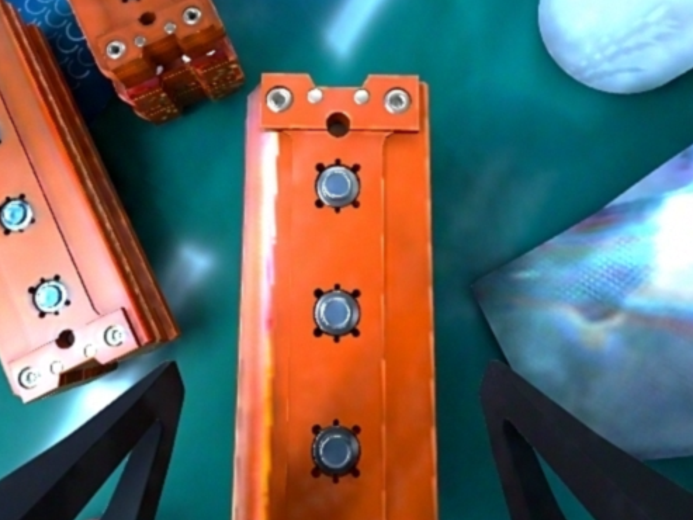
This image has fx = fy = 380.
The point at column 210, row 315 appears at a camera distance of 7.9 inches.
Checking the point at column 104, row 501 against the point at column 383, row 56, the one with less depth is the point at column 104, row 501.
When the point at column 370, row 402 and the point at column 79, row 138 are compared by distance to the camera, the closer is the point at column 370, row 402.
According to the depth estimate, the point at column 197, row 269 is 8.0 inches from the camera.
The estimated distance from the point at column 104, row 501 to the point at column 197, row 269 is 5.0 inches.
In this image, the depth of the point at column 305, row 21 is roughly 8.9 inches.
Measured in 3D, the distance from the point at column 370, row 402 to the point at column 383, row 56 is 7.8 inches.
